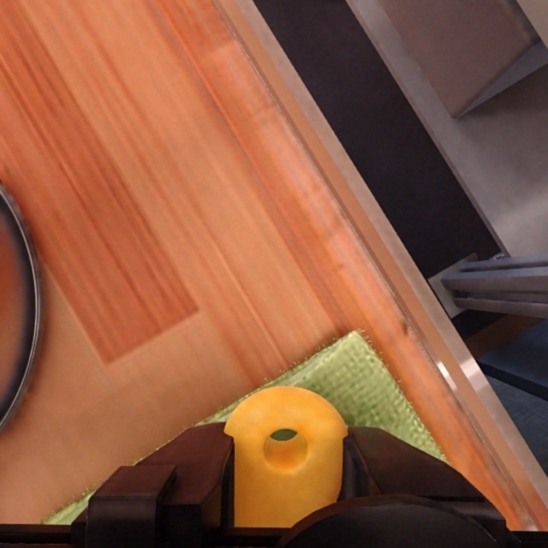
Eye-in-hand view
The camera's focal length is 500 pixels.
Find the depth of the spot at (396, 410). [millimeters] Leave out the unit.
130
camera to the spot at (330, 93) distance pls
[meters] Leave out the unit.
0.668
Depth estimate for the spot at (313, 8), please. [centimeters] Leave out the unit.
67.1
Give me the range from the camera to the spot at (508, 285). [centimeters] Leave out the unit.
41.5
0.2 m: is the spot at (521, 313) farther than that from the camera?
Yes
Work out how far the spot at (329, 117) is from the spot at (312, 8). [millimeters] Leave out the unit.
149
